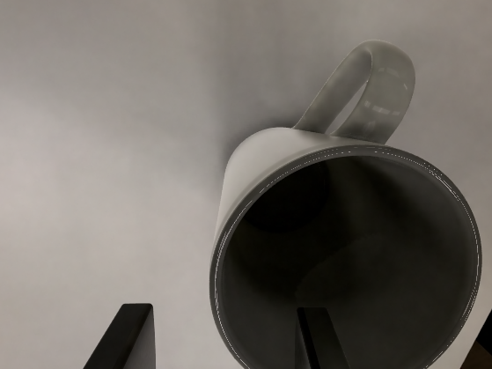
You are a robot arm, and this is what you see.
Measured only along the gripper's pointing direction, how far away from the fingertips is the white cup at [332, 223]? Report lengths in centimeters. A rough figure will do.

12

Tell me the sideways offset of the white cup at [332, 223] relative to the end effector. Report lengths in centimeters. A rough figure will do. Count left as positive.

-5

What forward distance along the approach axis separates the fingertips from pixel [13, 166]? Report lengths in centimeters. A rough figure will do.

14

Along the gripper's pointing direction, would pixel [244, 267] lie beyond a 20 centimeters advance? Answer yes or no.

No.

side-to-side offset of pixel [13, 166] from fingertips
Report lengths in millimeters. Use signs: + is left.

137

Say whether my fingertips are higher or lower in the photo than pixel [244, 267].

Lower.

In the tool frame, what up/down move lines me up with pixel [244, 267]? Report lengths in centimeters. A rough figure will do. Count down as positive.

2

